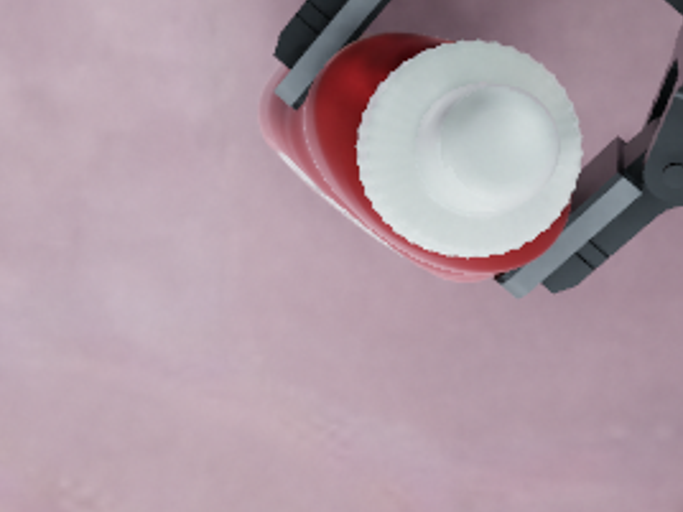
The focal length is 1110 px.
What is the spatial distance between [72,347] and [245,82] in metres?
0.103

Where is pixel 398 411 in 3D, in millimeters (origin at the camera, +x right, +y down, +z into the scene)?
(18, 50, 370)

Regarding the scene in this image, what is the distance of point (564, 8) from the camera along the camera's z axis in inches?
14.19

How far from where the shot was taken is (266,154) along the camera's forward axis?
0.358 metres

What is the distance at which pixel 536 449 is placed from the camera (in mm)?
374

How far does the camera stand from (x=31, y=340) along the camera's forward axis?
1.176 feet

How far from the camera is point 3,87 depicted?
0.349 meters

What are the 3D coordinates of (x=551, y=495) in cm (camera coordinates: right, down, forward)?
(6.8, 7.8, 37.6)

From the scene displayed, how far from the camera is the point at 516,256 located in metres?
0.227

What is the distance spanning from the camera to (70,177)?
1.162 feet

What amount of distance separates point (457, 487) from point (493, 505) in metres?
0.013

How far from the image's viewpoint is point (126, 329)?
36.1 centimetres

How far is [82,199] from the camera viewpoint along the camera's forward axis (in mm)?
355

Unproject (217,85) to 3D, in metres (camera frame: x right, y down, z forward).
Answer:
(-0.040, -0.055, 0.355)
